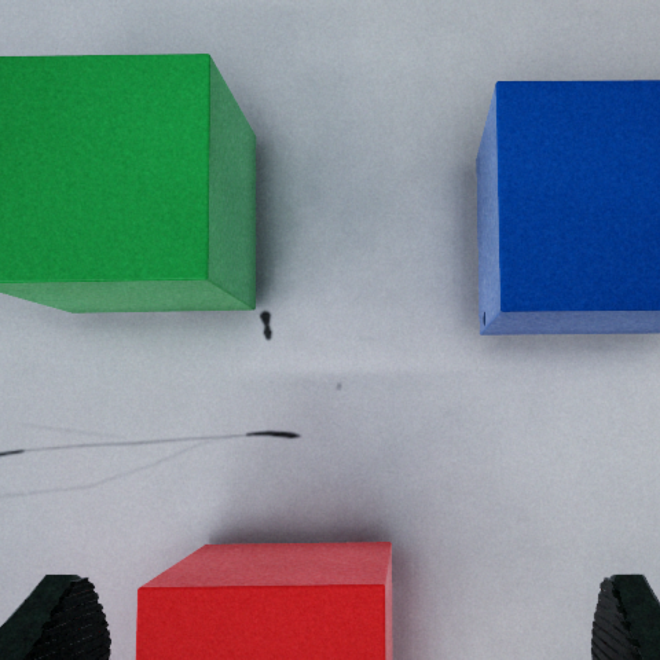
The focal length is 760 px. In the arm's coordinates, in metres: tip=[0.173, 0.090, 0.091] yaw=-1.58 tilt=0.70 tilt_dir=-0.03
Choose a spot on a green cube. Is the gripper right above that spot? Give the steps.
Green cube: pixel (103, 132)
Going straight down, the gripper lands at: (375, 532)
Gap right in the image ≈ -0.055 m
Gap up in the image ≈ 0.090 m
Image right, in the arm's axes = (cos(yaw), sin(yaw)) = (cos(-1.58), sin(-1.58)) = (-0.009, -1.000)
Image up, in the arm's axes = (-sin(yaw), cos(yaw)) = (1.000, -0.009)
Move = gap right * image right + gap up * image up = -0.055 * (-0.009, -1.000) + 0.090 * (1.000, -0.009) = (0.090, 0.054) m
Goal = tip + move = (0.173, 0.090) + (0.090, 0.054) = (0.263, 0.144) m
Distance to move = sqrt(0.090^2 + 0.054^2) = 0.105 m
Lined up (within 0.02 m)? 0.105 >= 0.02, so no
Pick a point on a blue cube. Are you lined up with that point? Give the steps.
Blue cube: pixel (616, 238)
Going straight down, the gripper lands at: (375, 532)
Gap right in the image ≈ 0.051 m
Gap up in the image ≈ 0.067 m
Image right, in the arm's axes = (cos(yaw), sin(yaw)) = (cos(-1.58), sin(-1.58)) = (-0.009, -1.000)
Image up, in the arm's axes = (-sin(yaw), cos(yaw)) = (1.000, -0.009)
Move = gap right * image right + gap up * image up = 0.051 * (-0.009, -1.000) + 0.067 * (1.000, -0.009) = (0.067, -0.052) m
Goal = tip + move = (0.173, 0.090) + (0.067, -0.052) = (0.240, 0.038) m
Distance to move = sqrt(0.067^2 + (-0.052)^2) = 0.085 m
Lined up (within 0.02 m)? 0.085 >= 0.02, so no
